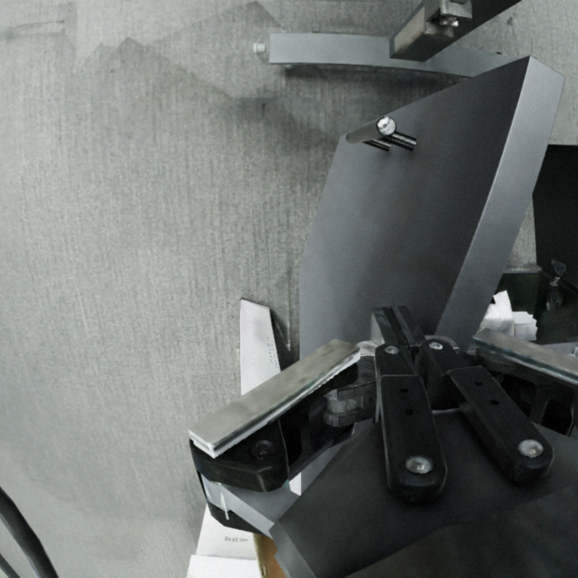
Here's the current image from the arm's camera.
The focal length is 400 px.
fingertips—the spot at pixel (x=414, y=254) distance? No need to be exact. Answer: 2 in
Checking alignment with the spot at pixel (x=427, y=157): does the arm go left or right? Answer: right
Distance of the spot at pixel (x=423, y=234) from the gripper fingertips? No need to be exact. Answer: 2 in
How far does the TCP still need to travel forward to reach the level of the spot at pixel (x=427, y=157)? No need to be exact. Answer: 3 in
